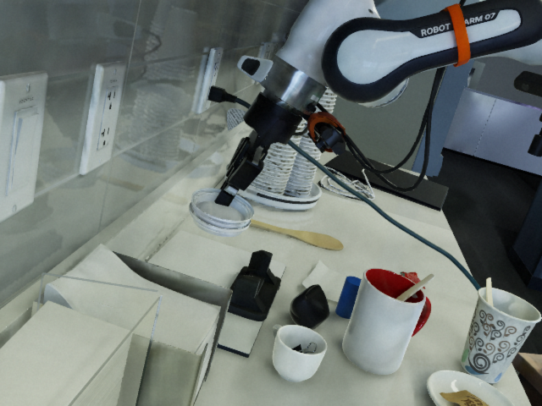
Distance between the white lid at pixel column 219, row 220 and the tray at pixel column 272, row 199 please
[A] 256 millimetres [B] 477 millimetres
B
How much farther off is the tray at pixel column 272, row 199 than the white lid at pixel column 219, row 220?
[A] 225 millimetres [B] 107 millimetres [C] 470 millimetres
C
What is the range offset of the wooden utensil at pixel column 309, row 237 behind the white paper cup at pixel column 506, row 327?
[A] 382 millimetres [B] 1298 millimetres [C] 863 millimetres [D] 574 millimetres
A
is the camera less than 2000 millimetres away from pixel column 360, row 335
[A] No [B] Yes
B
